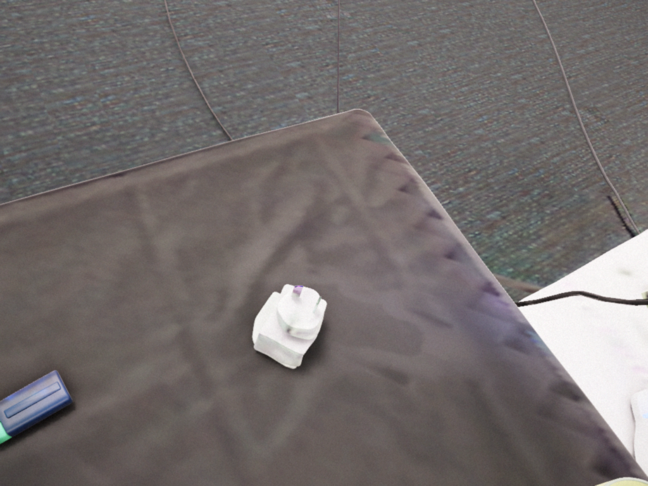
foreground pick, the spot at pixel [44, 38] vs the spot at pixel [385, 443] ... The spot at pixel [385, 443]
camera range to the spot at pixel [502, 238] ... 4ft
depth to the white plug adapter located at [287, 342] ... 1ft
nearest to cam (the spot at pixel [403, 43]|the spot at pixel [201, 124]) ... The spot at pixel [201, 124]
